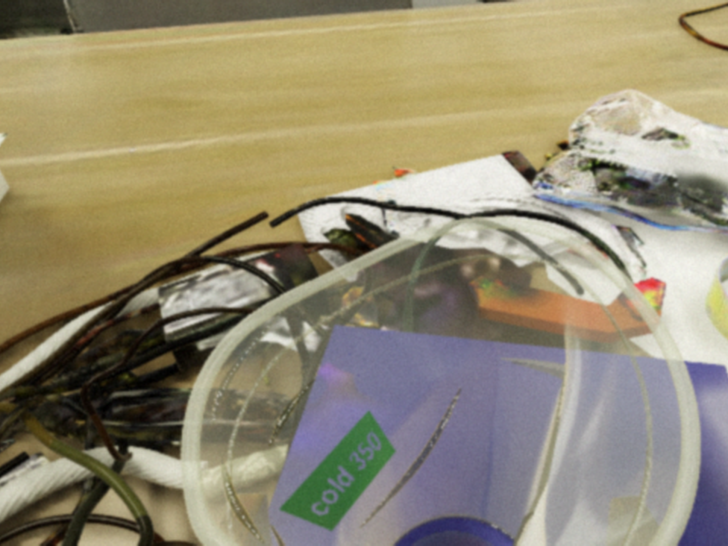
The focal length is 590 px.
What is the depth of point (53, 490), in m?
0.29
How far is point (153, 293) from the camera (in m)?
0.39
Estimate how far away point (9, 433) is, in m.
0.32
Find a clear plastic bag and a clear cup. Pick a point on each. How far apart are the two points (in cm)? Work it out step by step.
Clear plastic bag: at (616, 163), depth ≈ 46.0 cm
Clear cup: at (475, 398), depth ≈ 17.6 cm
Offset across the image ≈ 17.8 cm
Depth offset = 46.0 - 17.6 = 28.4 cm
Total distance = √(offset across the image² + depth offset²) = √(17.8² + 28.4²) = 33.5 cm
